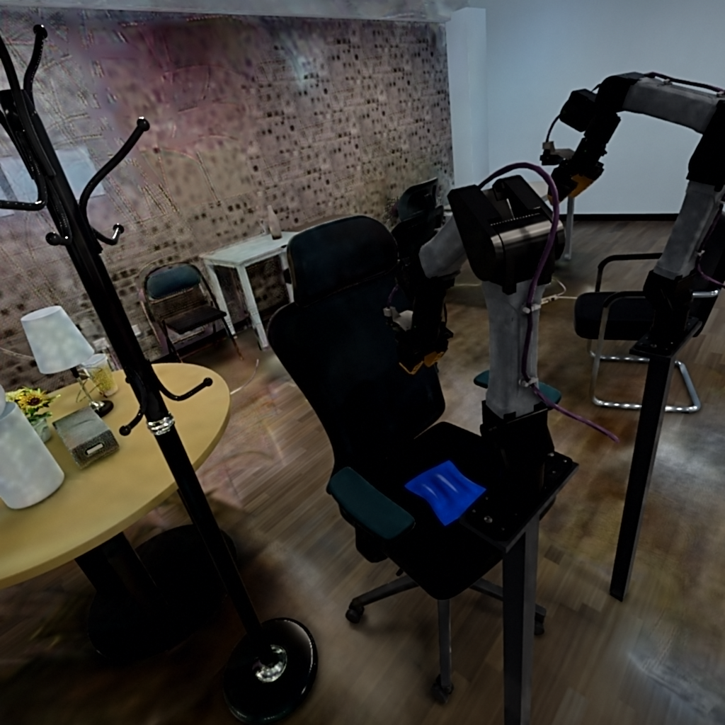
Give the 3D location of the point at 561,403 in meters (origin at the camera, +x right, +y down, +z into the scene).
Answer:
(1.108, 0.227, 2.400)

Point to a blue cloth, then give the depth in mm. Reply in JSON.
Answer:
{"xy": [446, 488], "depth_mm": 1237}

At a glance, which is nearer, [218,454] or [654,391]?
[654,391]

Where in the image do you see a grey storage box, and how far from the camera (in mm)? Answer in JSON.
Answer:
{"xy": [86, 440], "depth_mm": 1266}

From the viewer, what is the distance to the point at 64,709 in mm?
1422

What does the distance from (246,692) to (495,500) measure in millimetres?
1217

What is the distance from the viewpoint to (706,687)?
1.198 m

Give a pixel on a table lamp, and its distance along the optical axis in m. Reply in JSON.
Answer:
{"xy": [64, 343], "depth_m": 1.374}

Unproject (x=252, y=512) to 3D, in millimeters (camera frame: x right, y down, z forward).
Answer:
(-527, 717, 2060)

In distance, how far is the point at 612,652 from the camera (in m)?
1.308

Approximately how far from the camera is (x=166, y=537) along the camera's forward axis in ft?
6.538

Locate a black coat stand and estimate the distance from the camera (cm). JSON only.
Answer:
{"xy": [272, 692], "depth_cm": 133.1}

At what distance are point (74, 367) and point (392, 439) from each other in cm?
110.4

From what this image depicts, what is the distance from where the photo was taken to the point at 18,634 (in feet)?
5.558

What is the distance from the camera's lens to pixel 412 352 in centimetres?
85.8

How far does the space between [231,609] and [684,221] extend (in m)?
1.844

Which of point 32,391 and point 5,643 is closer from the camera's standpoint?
point 32,391

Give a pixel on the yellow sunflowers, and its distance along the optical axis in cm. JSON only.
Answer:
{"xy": [40, 400], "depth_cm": 140.9}

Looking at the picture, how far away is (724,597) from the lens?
1392 millimetres

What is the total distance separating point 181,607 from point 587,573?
1520mm

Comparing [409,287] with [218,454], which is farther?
[218,454]

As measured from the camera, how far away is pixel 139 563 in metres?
1.361
